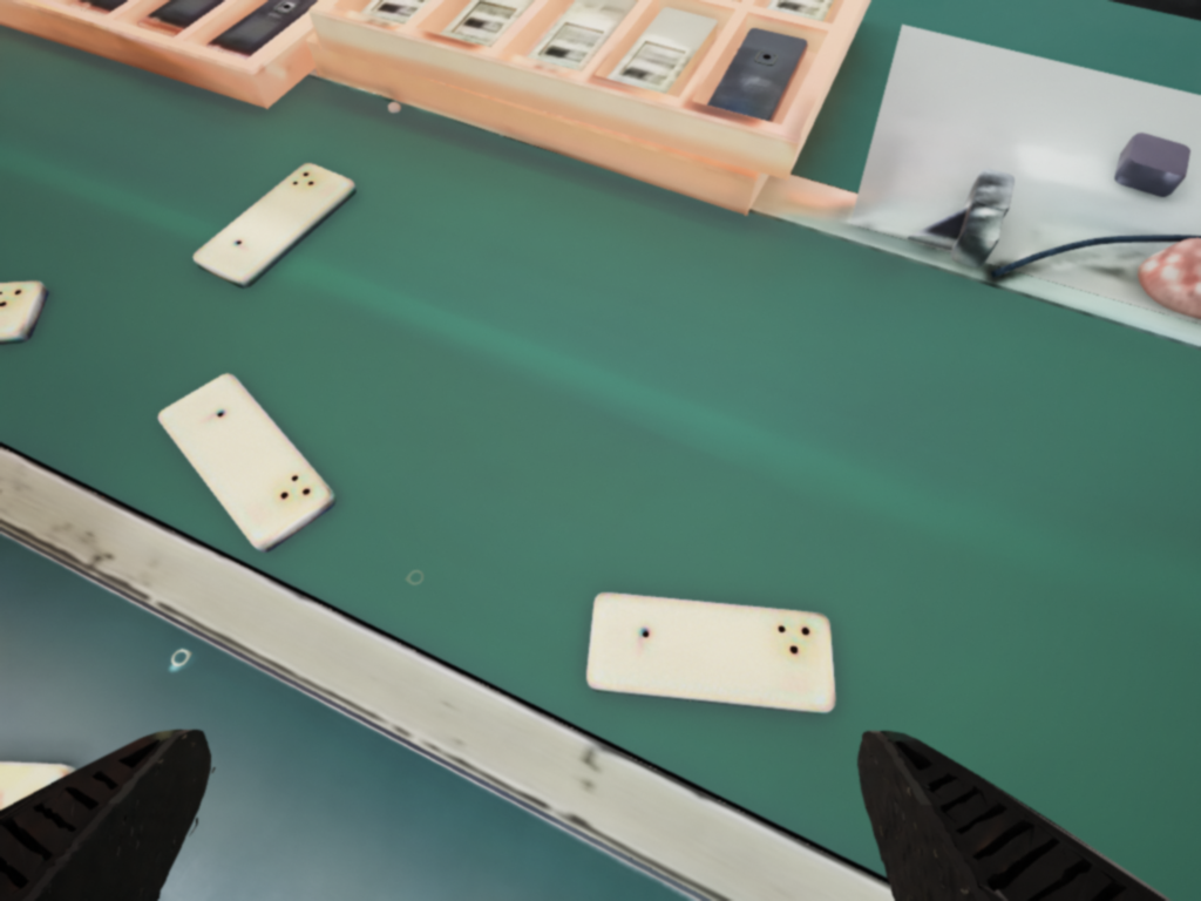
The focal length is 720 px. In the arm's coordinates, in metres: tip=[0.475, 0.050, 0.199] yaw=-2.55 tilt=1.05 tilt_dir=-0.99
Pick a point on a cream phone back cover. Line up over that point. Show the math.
Cream phone back cover: at (750, 644)
Spot straight below the gripper: (572, 805)
Error right in the image ≈ 0.089 m
Error up in the image ≈ 0.073 m
Image right, in the arm's axes = (cos(yaw), sin(yaw)) = (cos(-2.55), sin(-2.55)) = (-0.830, -0.558)
Image up, in the arm's axes = (-sin(yaw), cos(yaw)) = (0.558, -0.830)
Move = error right × image right + error up × image up = 0.089 × (-0.830, -0.558) + 0.073 × (0.558, -0.830) = (-0.033, -0.110) m
Target = tip + move = (0.475, 0.050) + (-0.033, -0.110) = (0.442, -0.060) m
Length of the move = √((-0.033)² + (-0.110)²) = 0.115 m
Lined up already (within 0.02 m)? 0.115 ≥ 0.02, so no
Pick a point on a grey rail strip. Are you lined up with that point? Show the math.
Grey rail strip: at (292, 629)
Spot straight below the gripper: (572, 805)
Error right in the image ≈ -0.145 m
Error up in the image ≈ 0.082 m
Image right, in the arm's axes = (cos(yaw), sin(yaw)) = (cos(-2.55), sin(-2.55)) = (-0.830, -0.558)
Image up, in the arm's axes = (-sin(yaw), cos(yaw)) = (0.558, -0.830)
Move = error right × image right + error up × image up = -0.145 × (-0.830, -0.558) + 0.082 × (0.558, -0.830) = (0.166, 0.013) m
Target = tip + move = (0.475, 0.050) + (0.166, 0.013) = (0.641, 0.063) m
Length of the move = √(0.166² + 0.013²) = 0.167 m
Lined up (within 0.02 m)? 0.167 ≥ 0.02, so no
